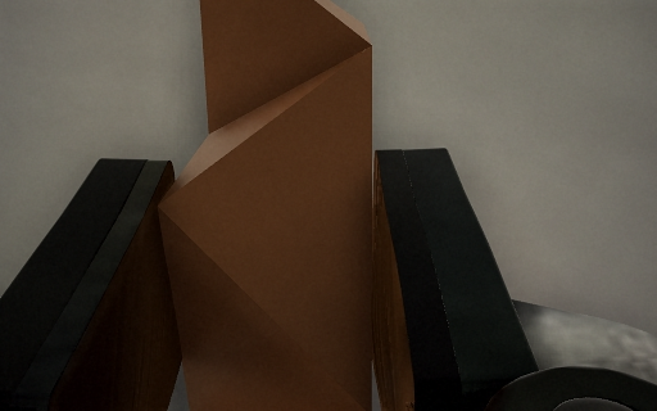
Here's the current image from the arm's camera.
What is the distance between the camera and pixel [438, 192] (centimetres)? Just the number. 6.4
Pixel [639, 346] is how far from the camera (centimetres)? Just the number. 4.9
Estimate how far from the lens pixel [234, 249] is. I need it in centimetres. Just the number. 6.7
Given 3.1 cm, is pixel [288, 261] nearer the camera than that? No.
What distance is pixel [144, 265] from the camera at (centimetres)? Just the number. 6.3
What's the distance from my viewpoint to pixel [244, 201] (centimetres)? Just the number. 6.8
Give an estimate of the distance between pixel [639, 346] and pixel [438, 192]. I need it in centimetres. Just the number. 2.1
